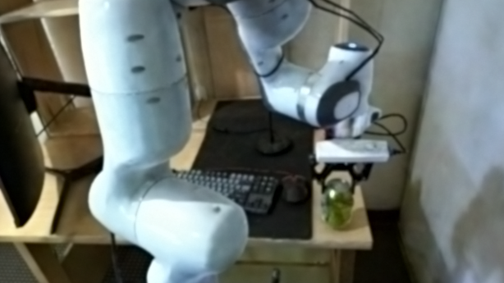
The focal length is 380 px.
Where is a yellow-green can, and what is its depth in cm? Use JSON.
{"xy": [337, 196], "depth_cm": 89.3}
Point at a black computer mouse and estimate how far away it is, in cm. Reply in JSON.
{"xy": [295, 190], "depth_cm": 105.9}
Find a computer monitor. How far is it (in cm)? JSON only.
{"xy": [6, 144], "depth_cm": 87.3}
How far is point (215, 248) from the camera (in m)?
0.45
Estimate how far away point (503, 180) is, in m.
0.96
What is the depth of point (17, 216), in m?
0.94
